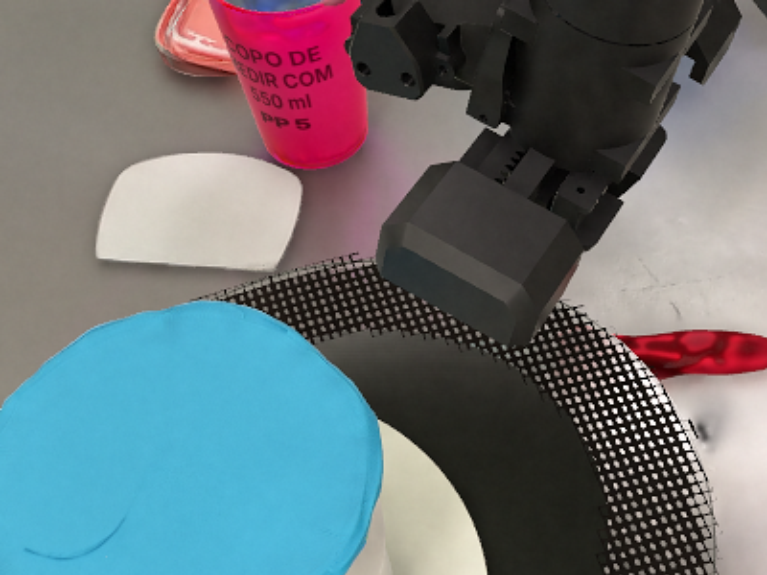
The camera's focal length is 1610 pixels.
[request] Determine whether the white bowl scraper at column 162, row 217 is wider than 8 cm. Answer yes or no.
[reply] yes
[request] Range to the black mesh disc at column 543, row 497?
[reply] 65.5 cm
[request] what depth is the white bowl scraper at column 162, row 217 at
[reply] 88.8 cm
